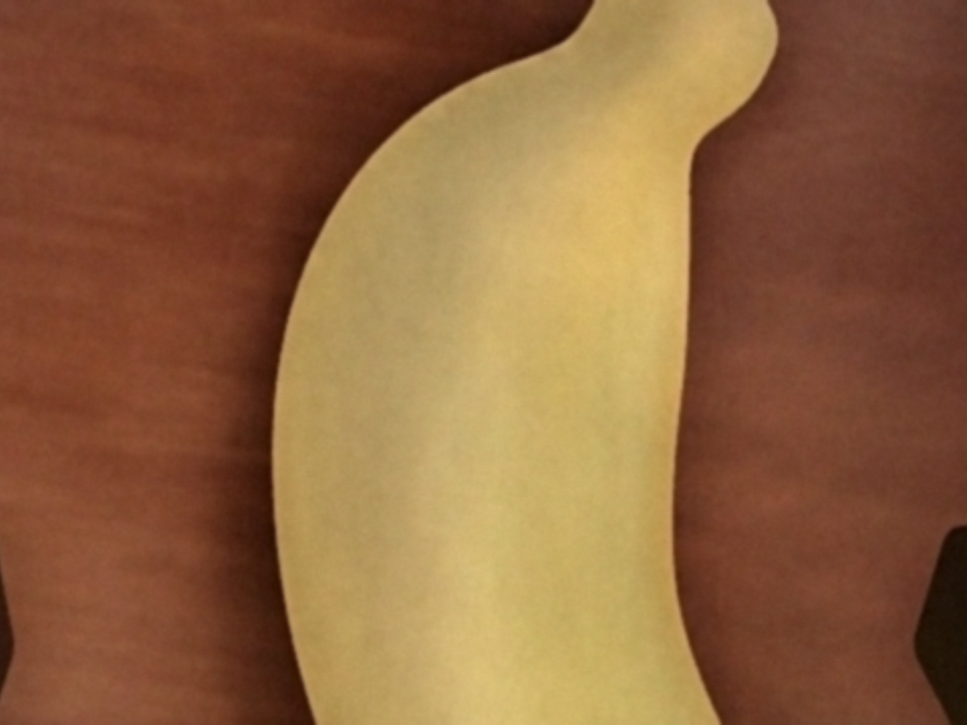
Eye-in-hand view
Sideways distance, fingertips to the spot at pixel 238,689?
1.9 cm to the left
Sideways distance, fingertips to the spot at pixel 325,63?
1.2 cm to the left
Along the approach axis only, how far from the fingertips to the spot at pixel 325,63?
[a] 24.2 cm
[b] 5.9 cm
[c] 11.9 cm
[d] 2.9 cm
[b] 5.9 cm
Does pointing the jaws straight at the spot at pixel 238,689 require an upward or a downward shift in the gripper camera image?
[a] up
[b] down
[b] down
In the approach direction, what's the distance between the fingertips and the spot at pixel 238,689?
1.5 cm
Need the vertical delta between the gripper's pointing axis and the spot at pixel 325,63 in gripper coordinates.
2.0 cm up
